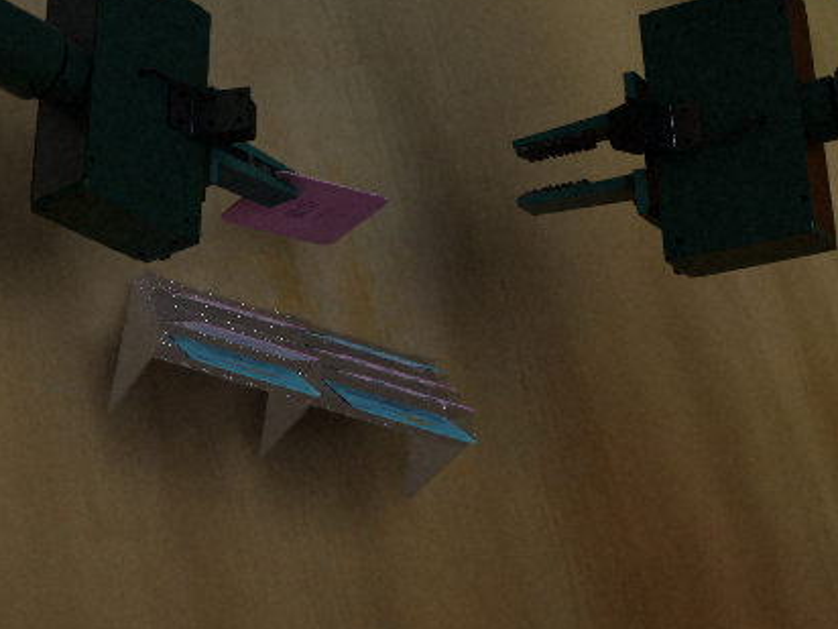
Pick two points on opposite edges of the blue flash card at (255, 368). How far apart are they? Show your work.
Physical size ≈ 8.1 cm
Edge pixels: (177, 344), (310, 385)
Size in pixels = √((310 − 177)² + (385 − 344)²) = 139 px
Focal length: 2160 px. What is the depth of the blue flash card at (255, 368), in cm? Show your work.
Depth = focal length × physical size / size in pixels = 2160 × 8.1 / 139 = 125.9 cm
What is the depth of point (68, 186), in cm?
115.1
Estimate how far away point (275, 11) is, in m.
1.511
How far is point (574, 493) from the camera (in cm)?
142.9
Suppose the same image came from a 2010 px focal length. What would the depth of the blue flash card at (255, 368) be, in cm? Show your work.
Depth = focal length × physical size / size in pixels = 2010 × 8.1 / 139 = 117.1 cm
